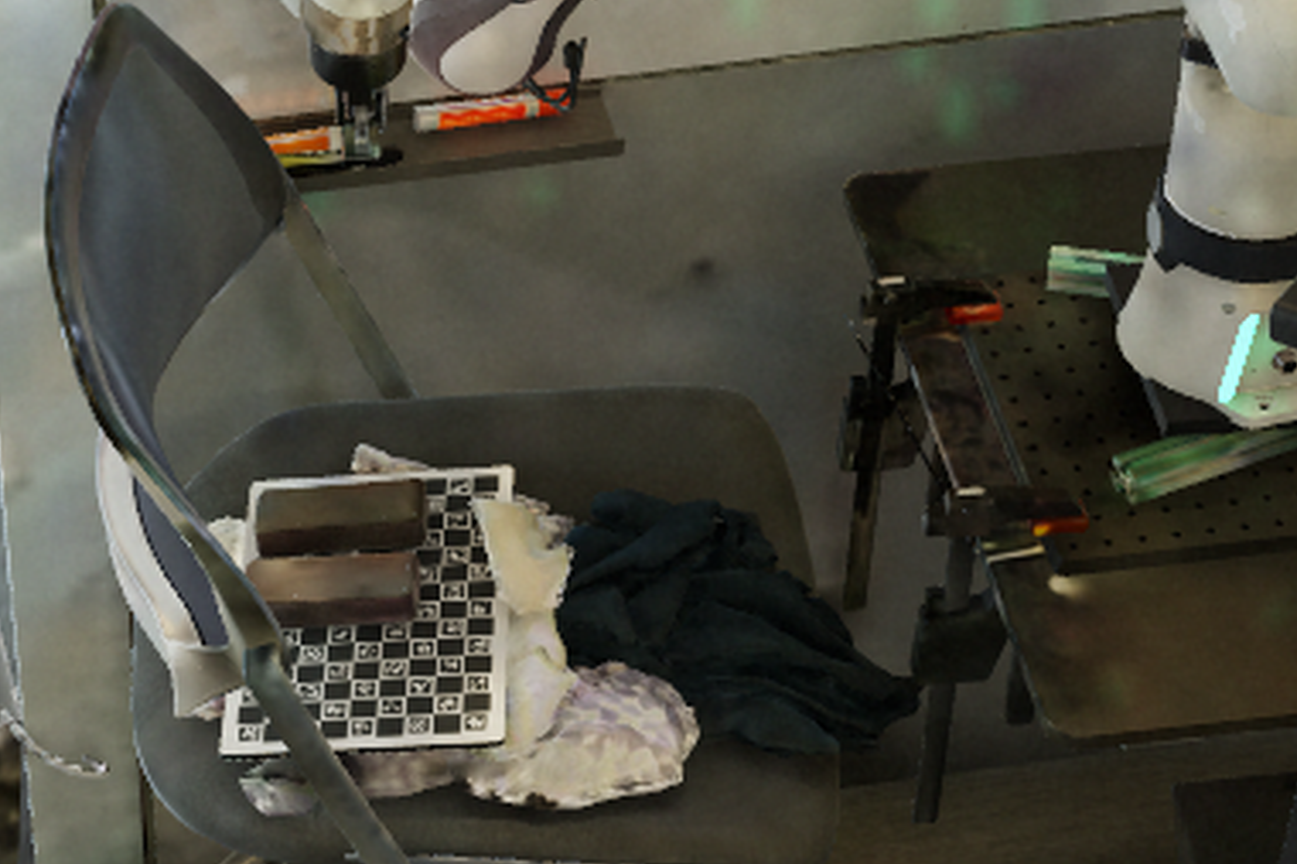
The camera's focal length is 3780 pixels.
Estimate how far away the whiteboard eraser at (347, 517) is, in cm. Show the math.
Actual size ≈ 13.2 cm
Endpoints: (252, 525), (429, 511)
Size in the image = √((429 - 252)² + (525 - 511)²) = 178 px
Depth = focal length × actual size / size in the image = 3780 × 13.2 / 178 = 280.3 cm
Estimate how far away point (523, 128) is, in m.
2.980
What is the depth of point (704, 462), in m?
2.904
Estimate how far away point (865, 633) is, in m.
3.496
